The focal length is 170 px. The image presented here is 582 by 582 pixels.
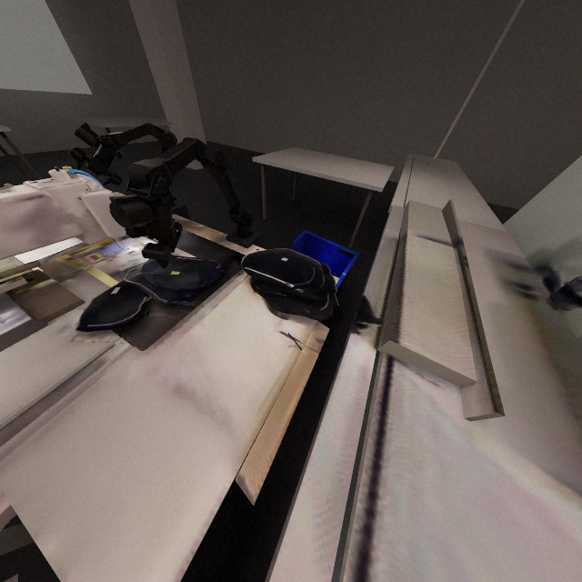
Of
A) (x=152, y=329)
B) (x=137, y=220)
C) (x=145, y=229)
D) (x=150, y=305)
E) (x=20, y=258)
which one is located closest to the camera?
(x=137, y=220)

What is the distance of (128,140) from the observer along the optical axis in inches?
33.43

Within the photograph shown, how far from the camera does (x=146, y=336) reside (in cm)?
52.2

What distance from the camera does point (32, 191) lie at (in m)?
0.462

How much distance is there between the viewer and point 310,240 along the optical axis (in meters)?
1.393

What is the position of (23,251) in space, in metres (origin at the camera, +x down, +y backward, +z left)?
(-0.108, -0.473, 0.730)

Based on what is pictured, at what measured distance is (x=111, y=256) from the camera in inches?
29.17

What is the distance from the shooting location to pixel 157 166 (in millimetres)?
421

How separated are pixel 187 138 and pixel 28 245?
528 mm

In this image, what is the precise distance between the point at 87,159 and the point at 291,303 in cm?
126.0

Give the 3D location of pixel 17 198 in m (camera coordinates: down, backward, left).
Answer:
(-0.232, -0.436, 0.686)

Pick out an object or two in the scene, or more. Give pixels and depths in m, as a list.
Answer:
- dark fabric panel [105,305]: 0.564 m

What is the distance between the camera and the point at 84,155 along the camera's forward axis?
33.73 inches

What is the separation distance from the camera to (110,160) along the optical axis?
0.886 metres

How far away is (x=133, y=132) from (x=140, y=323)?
0.951 meters

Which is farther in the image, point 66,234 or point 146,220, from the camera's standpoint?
point 66,234

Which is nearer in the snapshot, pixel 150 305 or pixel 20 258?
pixel 150 305

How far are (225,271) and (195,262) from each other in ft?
0.428
